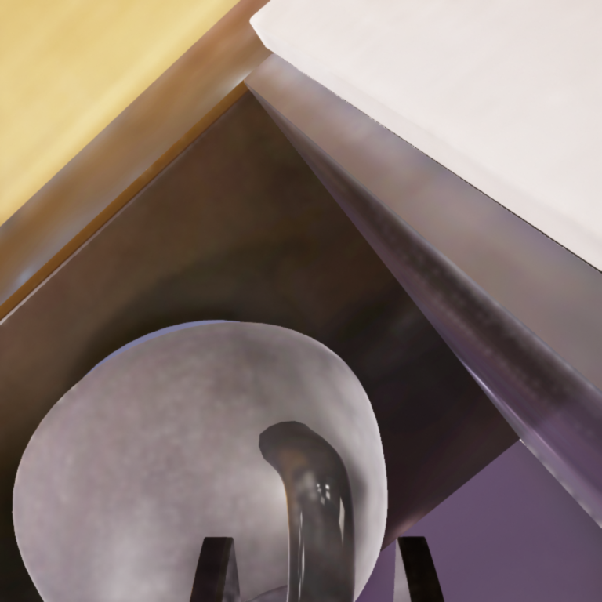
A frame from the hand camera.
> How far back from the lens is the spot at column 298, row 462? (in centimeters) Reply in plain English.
In camera coordinates, the spot at column 298, row 462 has a depth of 14.8 centimeters.
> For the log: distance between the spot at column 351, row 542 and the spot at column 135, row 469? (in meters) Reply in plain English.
Measured point to point, the spot at column 351, row 542 and the spot at column 135, row 469 are 0.059 meters apart.
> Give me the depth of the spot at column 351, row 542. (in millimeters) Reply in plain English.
The spot at column 351, row 542 sits 146 millimeters from the camera.
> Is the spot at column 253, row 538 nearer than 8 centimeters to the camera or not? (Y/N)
N
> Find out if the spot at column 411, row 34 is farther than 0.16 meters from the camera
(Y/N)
N
